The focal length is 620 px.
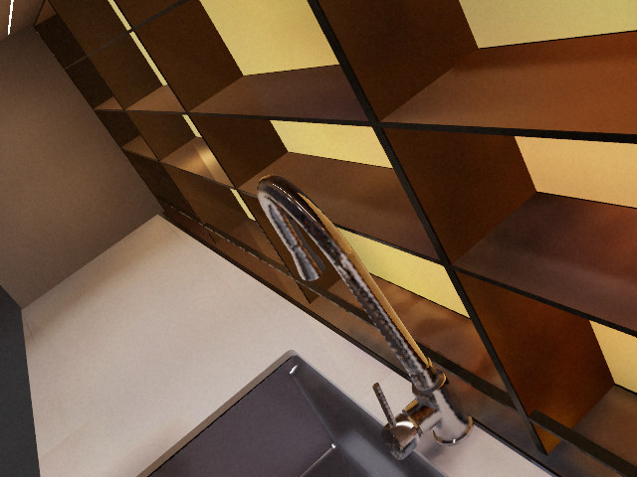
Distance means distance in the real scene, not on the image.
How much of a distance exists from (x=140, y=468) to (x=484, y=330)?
686 millimetres

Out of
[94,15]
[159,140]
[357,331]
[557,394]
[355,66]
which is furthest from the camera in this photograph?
[159,140]

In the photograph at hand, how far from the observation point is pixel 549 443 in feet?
2.209

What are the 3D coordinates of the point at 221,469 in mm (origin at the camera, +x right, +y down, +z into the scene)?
(-169, 402, 1078)

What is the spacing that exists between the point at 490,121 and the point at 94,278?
5.955ft

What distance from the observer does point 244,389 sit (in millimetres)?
1072

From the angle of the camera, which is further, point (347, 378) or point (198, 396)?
point (198, 396)

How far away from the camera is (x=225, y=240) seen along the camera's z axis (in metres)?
1.693

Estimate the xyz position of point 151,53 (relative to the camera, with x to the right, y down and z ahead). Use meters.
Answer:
(-0.264, -0.293, 0.981)

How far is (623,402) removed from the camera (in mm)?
681

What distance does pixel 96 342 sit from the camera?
5.108 ft

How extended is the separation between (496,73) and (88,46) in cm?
127.2

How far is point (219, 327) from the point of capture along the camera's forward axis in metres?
1.296

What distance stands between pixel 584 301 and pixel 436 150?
0.175m

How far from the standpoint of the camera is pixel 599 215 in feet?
1.703

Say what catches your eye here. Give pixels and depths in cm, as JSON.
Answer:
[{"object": "sink faucet lever", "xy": [401, 429], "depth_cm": 71.6}, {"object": "sink faucet spout", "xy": [288, 203], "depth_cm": 64.4}]

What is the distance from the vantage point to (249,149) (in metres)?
1.083
